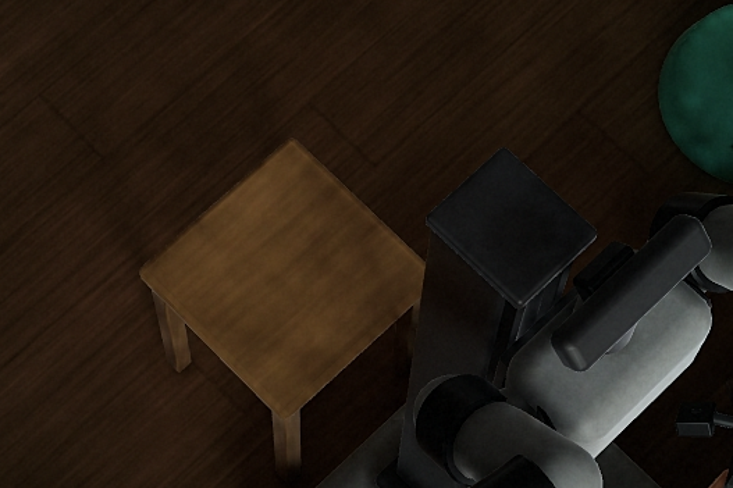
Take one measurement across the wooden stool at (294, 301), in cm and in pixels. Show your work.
Real size ≈ 29.9 cm
Opposite edges: (226, 364), (381, 221)
Size in pixels = √((381 − 226)² + (364 − 221)²) = 211 px
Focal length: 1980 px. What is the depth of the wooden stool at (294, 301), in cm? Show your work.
Depth = focal length × real size ÷ size in pixels = 1980 × 29.9 ÷ 211 = 280.6 cm
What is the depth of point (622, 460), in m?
2.87
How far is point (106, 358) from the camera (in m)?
3.13
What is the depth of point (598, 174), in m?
3.24
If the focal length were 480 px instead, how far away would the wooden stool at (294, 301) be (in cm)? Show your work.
Depth = focal length × real size ÷ size in pixels = 480 × 29.9 ÷ 211 = 68.0 cm
